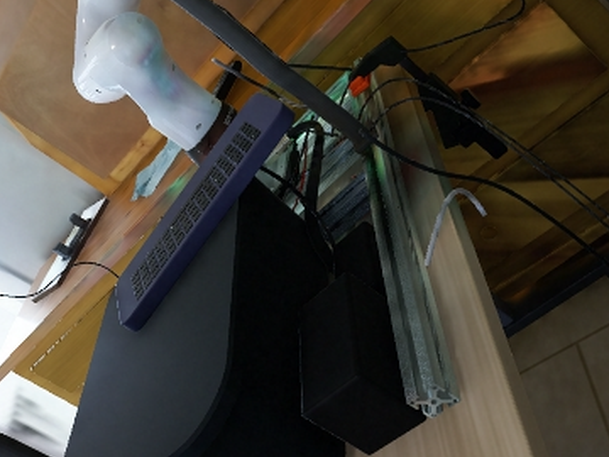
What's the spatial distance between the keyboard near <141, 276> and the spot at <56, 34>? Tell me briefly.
Around 3.3 feet.
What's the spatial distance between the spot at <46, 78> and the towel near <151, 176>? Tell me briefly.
Around 1.4 feet.
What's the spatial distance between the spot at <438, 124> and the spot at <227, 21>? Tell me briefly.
Around 1.5 feet.
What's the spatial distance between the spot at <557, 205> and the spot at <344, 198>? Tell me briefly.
Around 2.3 feet.
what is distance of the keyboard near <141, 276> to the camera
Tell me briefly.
3.2 feet, roughly.
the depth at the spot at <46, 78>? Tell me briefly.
Somewhere near 5.9 feet.
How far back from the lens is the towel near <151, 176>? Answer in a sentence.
It's about 5.6 feet away.
